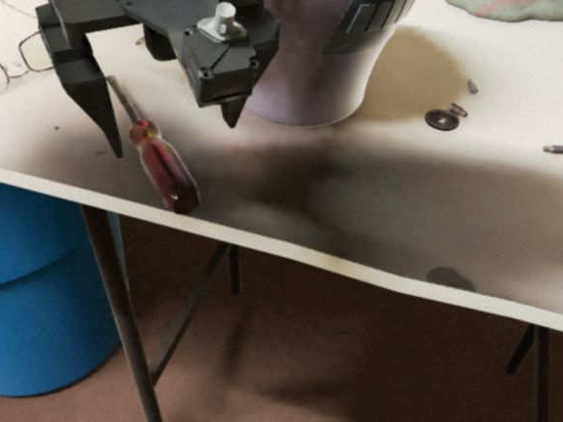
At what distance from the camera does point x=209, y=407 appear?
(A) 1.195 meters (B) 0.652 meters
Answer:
(A)
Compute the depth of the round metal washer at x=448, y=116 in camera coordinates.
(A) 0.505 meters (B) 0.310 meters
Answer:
(A)
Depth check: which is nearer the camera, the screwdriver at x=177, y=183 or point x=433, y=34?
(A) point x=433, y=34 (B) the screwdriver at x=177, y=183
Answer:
(B)
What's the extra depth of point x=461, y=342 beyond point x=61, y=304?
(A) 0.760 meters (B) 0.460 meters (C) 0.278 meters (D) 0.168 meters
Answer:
(C)
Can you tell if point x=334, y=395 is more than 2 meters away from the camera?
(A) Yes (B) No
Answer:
(B)
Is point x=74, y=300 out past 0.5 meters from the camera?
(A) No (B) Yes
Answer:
(B)
